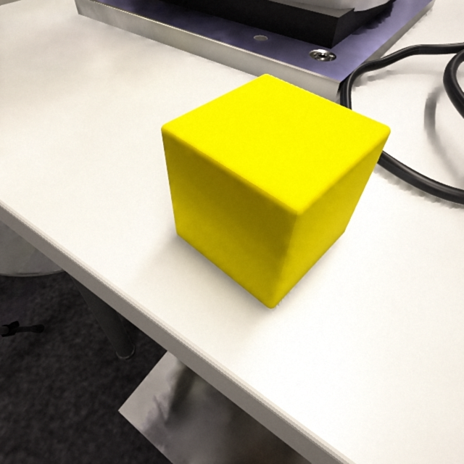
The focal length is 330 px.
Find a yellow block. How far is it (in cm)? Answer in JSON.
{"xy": [289, 188], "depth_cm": 8.0}
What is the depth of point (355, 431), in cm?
9.1
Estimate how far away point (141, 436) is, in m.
0.708
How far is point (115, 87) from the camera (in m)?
0.213
